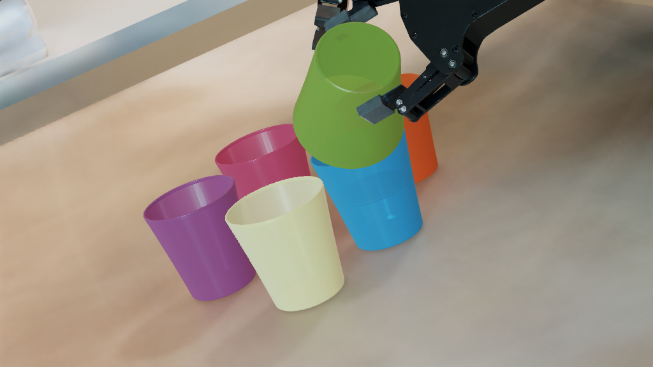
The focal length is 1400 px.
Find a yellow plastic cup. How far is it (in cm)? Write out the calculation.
Location: (287, 260)
Edge pixels: (252, 265), (331, 225)
Size in pixels = sqrt((331 - 252)^2 + (265 - 225)^2) = 89 px
True size: about 6.6 cm
Depth = focal length * true size / size in pixels = 1400 * 6.6 / 89 = 103.8 cm
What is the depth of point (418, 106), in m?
0.883
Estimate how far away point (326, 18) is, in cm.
112.1
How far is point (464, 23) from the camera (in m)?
0.872
